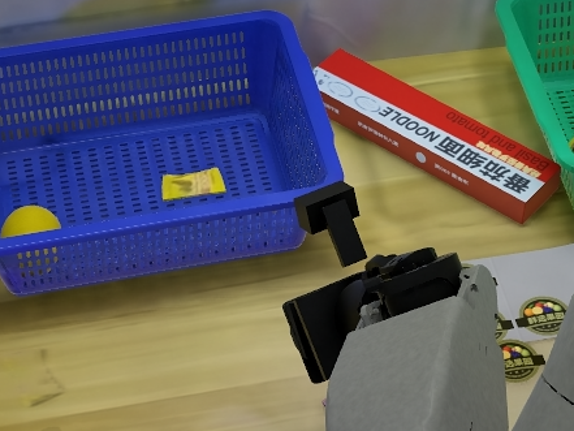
Please determine how far apart the red noodle box at <482, 163> and the blue plastic basket at <87, 189> are. [m] Just the number.
Answer:
0.38
Please determine how far apart the green plastic basket at <562, 107> and the surface at <227, 22> are. [m] Just the number.
Answer:
0.36
Please determine how far apart the yellow wrapped candy at <188, 189> and the surface at <150, 70> are. [m] Just the number.
Answer:
0.13
Please determine how far apart the surface at <68, 180> and the surface at <292, 224> are. [m] Just the number.
Answer:
0.25
